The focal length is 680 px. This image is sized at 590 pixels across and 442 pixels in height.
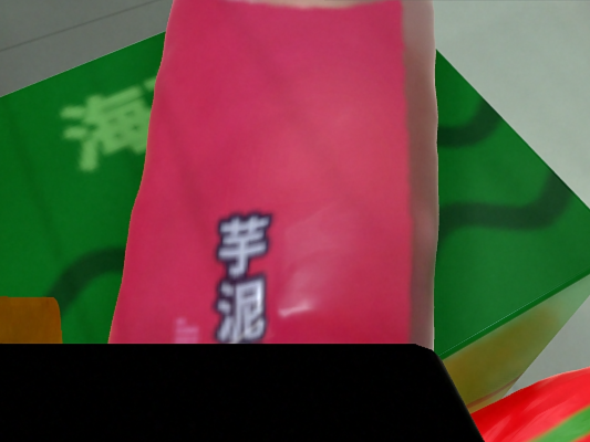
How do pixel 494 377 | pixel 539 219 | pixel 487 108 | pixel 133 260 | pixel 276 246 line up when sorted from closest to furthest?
pixel 276 246, pixel 133 260, pixel 539 219, pixel 487 108, pixel 494 377

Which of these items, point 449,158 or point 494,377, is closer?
point 449,158

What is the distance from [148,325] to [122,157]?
89 millimetres

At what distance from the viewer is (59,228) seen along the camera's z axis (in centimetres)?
20.5

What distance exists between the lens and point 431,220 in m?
0.163

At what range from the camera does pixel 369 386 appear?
32 mm

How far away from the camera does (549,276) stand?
0.642 ft

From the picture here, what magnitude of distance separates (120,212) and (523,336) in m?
0.134

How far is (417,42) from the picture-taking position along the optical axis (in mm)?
191

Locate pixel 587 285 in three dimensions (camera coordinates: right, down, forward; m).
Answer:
(0.089, 0.020, 0.209)

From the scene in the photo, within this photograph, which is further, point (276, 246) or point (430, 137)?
point (430, 137)

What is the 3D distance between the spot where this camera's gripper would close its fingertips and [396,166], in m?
0.054

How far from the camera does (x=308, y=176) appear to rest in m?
0.151

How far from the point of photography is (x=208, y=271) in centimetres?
14.2

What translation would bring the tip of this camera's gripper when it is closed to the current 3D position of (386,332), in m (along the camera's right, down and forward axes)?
(0.013, 0.004, 0.024)

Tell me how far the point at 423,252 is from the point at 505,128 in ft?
0.284

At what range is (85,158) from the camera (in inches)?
8.61

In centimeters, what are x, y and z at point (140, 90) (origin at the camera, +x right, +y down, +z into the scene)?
(-5.3, -4.5, 23.4)

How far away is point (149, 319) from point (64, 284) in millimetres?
62

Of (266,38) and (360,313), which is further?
(266,38)

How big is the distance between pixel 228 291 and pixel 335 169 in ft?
0.122

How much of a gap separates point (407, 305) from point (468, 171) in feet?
0.262

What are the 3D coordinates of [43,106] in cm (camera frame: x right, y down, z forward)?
(-8.6, -3.9, 23.0)

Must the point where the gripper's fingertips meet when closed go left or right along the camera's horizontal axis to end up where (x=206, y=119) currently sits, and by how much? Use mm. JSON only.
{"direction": "left", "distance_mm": 28}

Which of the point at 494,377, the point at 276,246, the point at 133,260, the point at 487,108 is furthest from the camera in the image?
the point at 494,377

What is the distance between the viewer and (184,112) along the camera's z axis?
0.176 metres

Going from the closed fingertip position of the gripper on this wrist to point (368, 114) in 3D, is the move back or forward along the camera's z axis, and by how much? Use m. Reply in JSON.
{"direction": "forward", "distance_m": 0.046}
